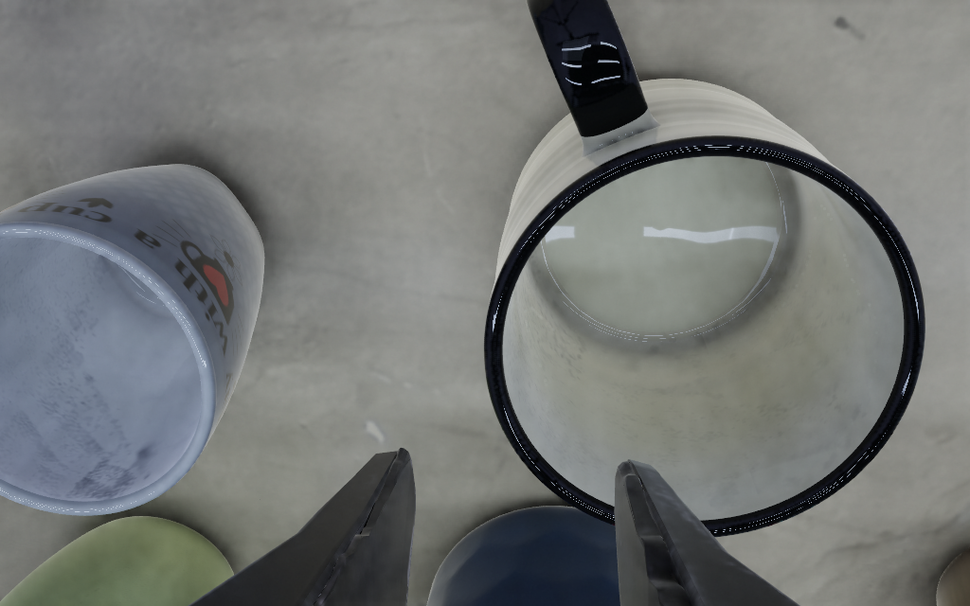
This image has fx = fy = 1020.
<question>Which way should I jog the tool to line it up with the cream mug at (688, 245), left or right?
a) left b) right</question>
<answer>b</answer>
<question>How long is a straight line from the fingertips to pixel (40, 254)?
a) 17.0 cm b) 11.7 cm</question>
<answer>a</answer>
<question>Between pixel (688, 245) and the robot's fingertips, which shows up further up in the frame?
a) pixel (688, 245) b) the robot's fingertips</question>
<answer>a</answer>
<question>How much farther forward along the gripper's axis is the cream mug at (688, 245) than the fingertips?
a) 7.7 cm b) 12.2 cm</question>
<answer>b</answer>
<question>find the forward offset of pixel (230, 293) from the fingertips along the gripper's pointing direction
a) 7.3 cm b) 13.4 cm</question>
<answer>a</answer>
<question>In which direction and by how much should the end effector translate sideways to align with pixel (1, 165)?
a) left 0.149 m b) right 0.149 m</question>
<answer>a</answer>
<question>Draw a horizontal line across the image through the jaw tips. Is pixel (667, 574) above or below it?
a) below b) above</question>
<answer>a</answer>
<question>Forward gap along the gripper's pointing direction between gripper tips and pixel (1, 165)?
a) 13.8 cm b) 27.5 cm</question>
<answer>a</answer>
